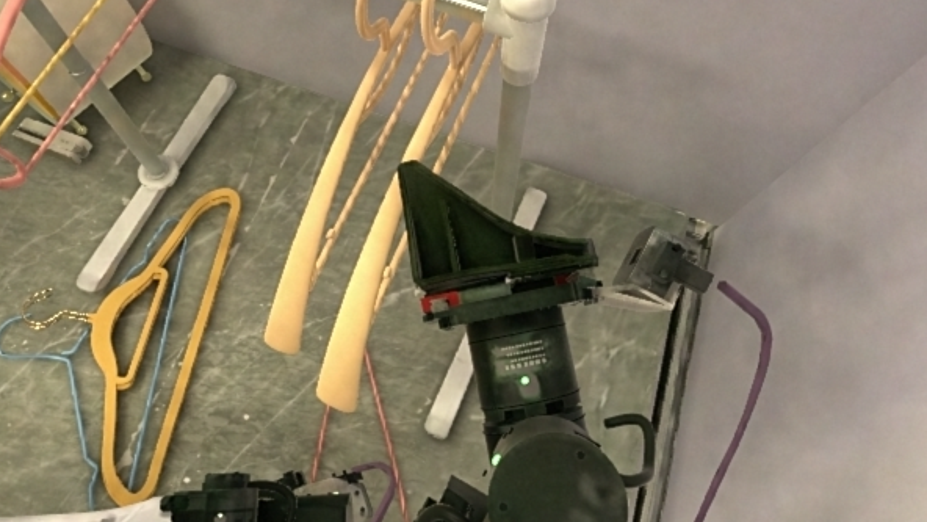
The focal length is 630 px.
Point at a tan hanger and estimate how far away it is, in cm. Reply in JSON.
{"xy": [360, 309], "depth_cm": 38.5}
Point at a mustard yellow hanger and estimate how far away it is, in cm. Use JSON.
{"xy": [102, 333], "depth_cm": 80.6}
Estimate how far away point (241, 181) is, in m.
0.929
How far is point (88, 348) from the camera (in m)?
0.819
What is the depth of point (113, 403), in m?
0.775
